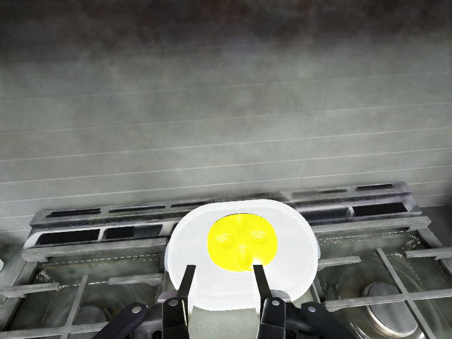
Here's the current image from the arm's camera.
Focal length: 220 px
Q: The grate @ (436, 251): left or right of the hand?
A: Right for the grate @ (436, 251).
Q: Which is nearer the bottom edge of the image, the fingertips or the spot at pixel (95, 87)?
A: The fingertips are closer to the bottom edge than the spot at pixel (95, 87).
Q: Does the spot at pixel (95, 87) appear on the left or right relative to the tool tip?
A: Left, judging by the image.
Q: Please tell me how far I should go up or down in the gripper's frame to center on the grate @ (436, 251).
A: You'd move 2.9 inches down.
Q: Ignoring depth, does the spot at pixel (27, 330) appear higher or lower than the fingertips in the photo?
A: In the photo, the spot at pixel (27, 330) appears lower than the fingertips.
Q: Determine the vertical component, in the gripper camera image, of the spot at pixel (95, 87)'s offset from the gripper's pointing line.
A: 6.8 inches up.
